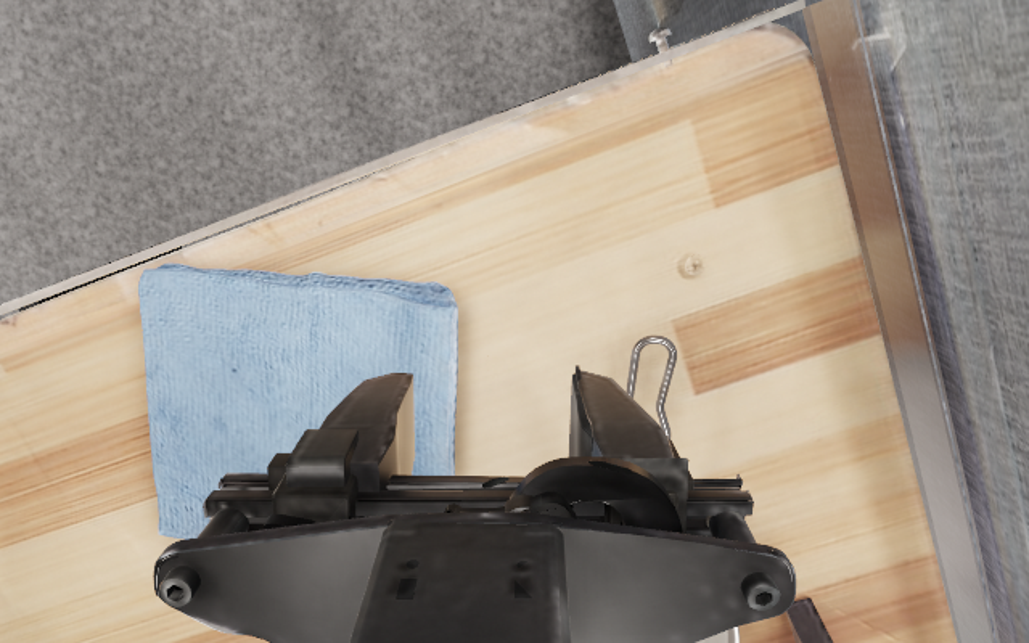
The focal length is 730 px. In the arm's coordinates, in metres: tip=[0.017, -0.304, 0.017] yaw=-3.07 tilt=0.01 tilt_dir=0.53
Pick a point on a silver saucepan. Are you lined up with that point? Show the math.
Silver saucepan: at (663, 384)
Spot straight below the gripper: (498, 324)
Offset right in the image ≈ 0.052 m
Offset up in the image ≈ -0.012 m
Image right, in the arm's axes = (cos(yaw), sin(yaw)) = (cos(-3.07), sin(-3.07)) = (-0.997, -0.072)
Image up, in the arm's axes = (-sin(yaw), cos(yaw)) = (0.072, -0.997)
Move = offset right × image right + offset up × image up = 0.052 × (-0.997, -0.072) + (-0.012) × (0.072, -0.997) = (-0.053, 0.008) m
Target = tip + move = (0.017, -0.304) + (-0.053, 0.008) = (-0.036, -0.296) m
Length of the move = √((-0.053)² + 0.008²) = 0.054 m
Lined up (within 0.02 m)? 0.054 ≥ 0.02, so no
